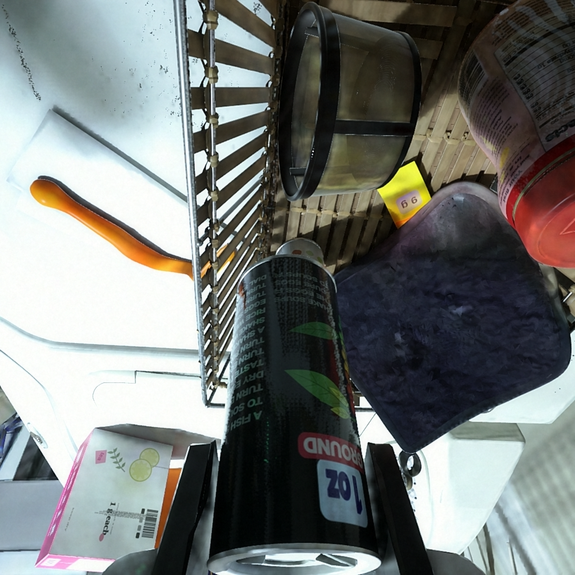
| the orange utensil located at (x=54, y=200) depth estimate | 255 millimeters. |
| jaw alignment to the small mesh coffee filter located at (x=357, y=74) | Right 28 millimeters, up 98 millimeters. |
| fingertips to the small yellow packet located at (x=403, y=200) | Right 85 millimeters, up 19 millimeters, forward 199 millimeters. |
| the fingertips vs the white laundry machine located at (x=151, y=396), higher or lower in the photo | Lower. |
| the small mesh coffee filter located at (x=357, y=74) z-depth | 152 millimeters. |
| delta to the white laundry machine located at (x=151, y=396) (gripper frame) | Left 167 millimeters, down 238 millimeters, forward 253 millimeters. |
